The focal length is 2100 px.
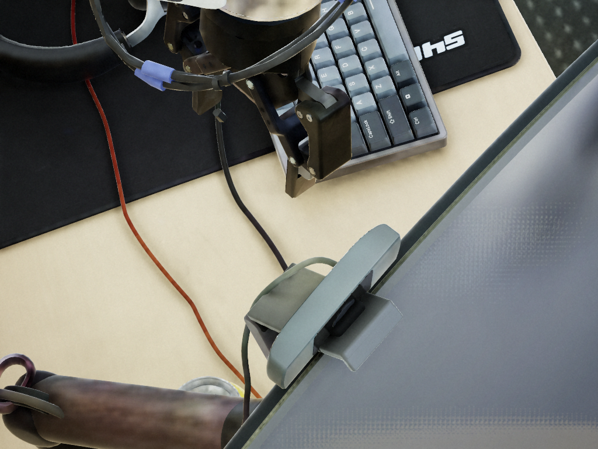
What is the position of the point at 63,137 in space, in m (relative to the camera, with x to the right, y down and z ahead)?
(-0.194, -0.072, 1.726)

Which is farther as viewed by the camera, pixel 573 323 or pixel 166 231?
pixel 166 231

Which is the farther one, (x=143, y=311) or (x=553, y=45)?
(x=553, y=45)

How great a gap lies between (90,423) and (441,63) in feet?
1.840

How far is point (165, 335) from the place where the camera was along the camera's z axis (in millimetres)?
1627

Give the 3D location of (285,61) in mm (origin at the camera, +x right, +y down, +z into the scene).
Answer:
(-8, -99, 1272)

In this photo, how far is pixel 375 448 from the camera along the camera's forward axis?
1.077m

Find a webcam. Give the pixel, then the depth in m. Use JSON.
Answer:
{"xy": [305, 325], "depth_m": 0.957}

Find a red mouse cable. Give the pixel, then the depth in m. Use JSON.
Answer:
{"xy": [233, 369], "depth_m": 1.596}

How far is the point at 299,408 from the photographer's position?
0.996 metres

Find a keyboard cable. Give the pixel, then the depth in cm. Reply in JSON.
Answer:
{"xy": [226, 171], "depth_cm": 168.1}

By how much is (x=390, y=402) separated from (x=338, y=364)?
71 millimetres

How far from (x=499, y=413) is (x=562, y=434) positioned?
9.2 centimetres

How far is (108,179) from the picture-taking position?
170.0cm

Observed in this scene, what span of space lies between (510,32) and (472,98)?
6.7 cm

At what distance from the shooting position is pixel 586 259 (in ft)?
3.787

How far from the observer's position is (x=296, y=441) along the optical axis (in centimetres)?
100.7

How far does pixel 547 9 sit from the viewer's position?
2.634 meters

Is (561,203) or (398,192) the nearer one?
(561,203)

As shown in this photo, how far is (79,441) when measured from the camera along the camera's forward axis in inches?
50.56
